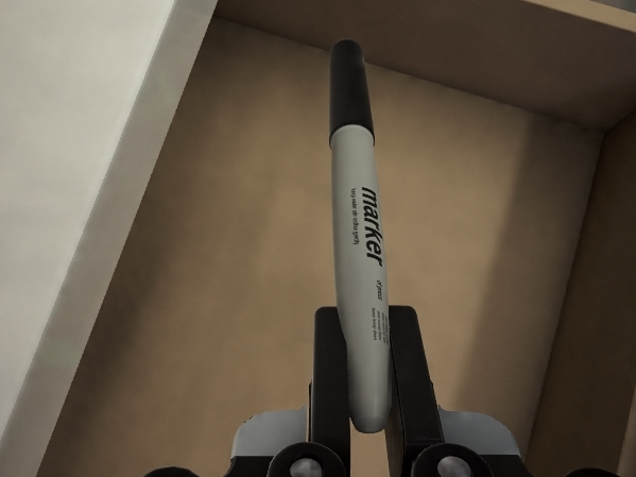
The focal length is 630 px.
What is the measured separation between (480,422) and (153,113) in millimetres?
152

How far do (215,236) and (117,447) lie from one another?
0.126 metres

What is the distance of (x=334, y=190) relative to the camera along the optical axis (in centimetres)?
15.3

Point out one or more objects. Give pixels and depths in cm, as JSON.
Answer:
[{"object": "grey pen", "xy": [360, 270], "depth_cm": 13.1}]

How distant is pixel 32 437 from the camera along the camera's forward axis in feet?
0.645

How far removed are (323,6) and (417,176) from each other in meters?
0.109

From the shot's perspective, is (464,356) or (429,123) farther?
(429,123)

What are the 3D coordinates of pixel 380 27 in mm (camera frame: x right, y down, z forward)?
(34, -113, 337)

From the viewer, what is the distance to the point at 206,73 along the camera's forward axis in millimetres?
380

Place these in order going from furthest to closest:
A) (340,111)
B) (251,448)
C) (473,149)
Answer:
(473,149), (340,111), (251,448)

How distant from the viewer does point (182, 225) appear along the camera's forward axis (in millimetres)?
363

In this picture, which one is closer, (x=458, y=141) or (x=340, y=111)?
(x=340, y=111)

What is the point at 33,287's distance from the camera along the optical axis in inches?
7.20

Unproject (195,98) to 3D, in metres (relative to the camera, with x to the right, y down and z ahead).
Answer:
(-0.073, -0.084, 0.377)

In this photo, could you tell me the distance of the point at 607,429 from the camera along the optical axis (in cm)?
26.0

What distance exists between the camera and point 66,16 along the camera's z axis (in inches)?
7.80

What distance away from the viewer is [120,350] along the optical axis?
350 millimetres

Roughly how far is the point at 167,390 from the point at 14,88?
201 millimetres
